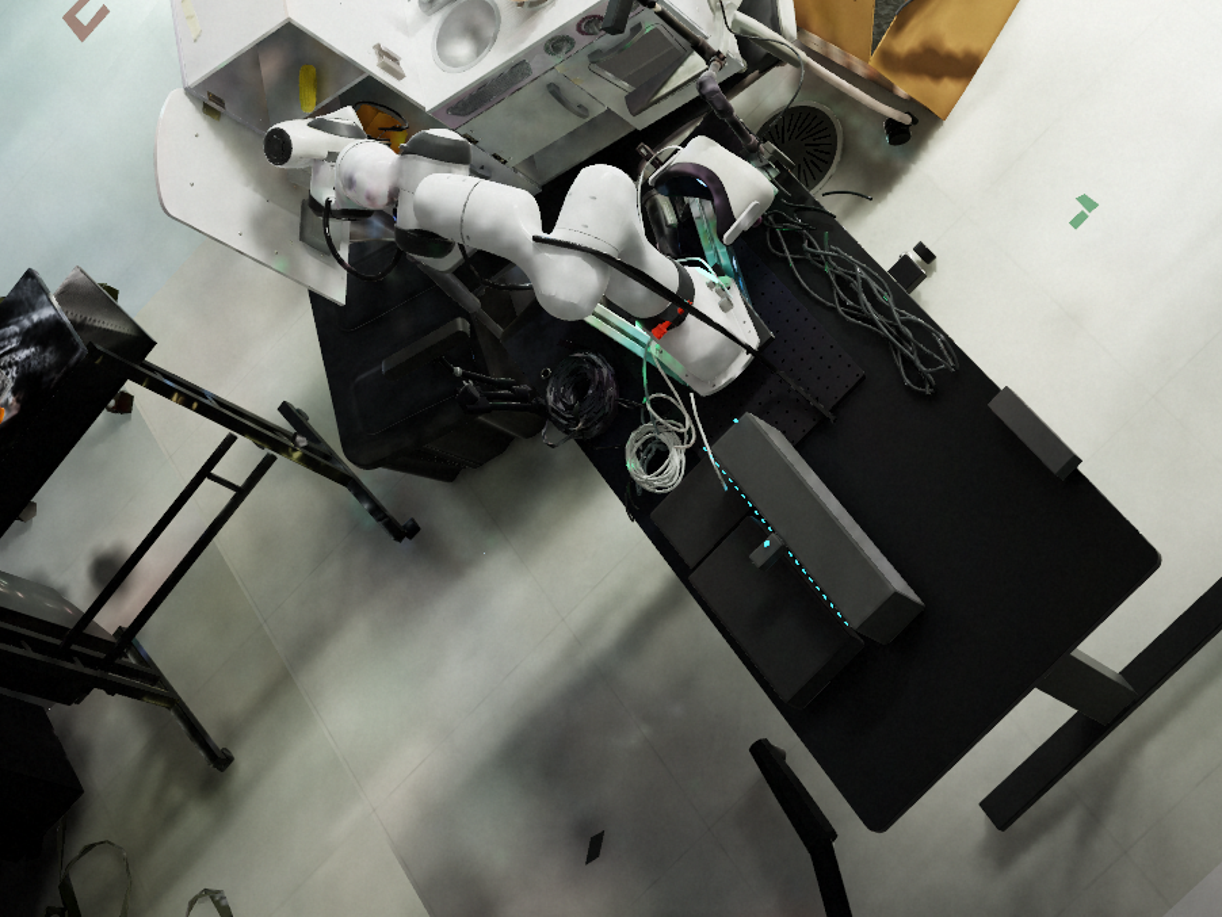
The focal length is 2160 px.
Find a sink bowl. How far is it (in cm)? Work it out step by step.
Pixel: (472, 41)
Edge pixels: (436, 63), (497, 2)
Size in pixels = √((497 - 436)² + (63 - 2)²) = 86 px
True size ≈ 16.6 cm
Depth = focal length × true size / size in pixels = 2160 × 16.6 / 86 = 416.9 cm
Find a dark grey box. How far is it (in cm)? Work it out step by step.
Pixel: (760, 470)
Edge pixels: (719, 440), (888, 643)
Size in pixels = √((888 - 719)² + (643 - 440)²) = 264 px
True size ≈ 43.1 cm
Depth = focal length × true size / size in pixels = 2160 × 43.1 / 264 = 352.6 cm
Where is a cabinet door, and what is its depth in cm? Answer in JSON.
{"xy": [520, 119], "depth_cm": 418.2}
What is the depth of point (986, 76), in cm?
451.3
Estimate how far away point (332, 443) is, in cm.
515.6
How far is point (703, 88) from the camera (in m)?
3.588
